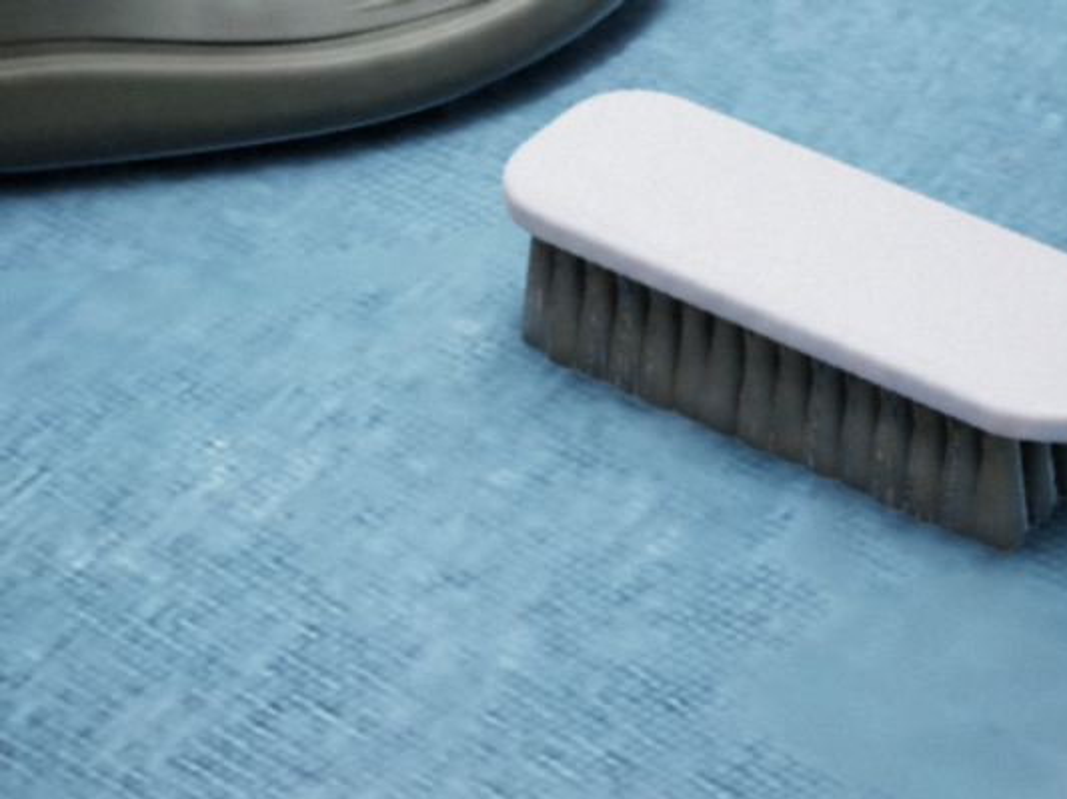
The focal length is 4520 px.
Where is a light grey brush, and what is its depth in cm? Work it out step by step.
Position in the image: (647, 265)
Edge pixels: (826, 478), (936, 200)
Size in pixels = √((936 − 826)² + (478 − 200)²) = 299 px
Actual size ≈ 4.4 cm
Depth = focal length × actual size / size in pixels = 4520 × 4.4 / 299 = 66.5 cm
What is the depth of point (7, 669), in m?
0.62
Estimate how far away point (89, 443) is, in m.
0.67
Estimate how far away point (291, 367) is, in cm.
68.1
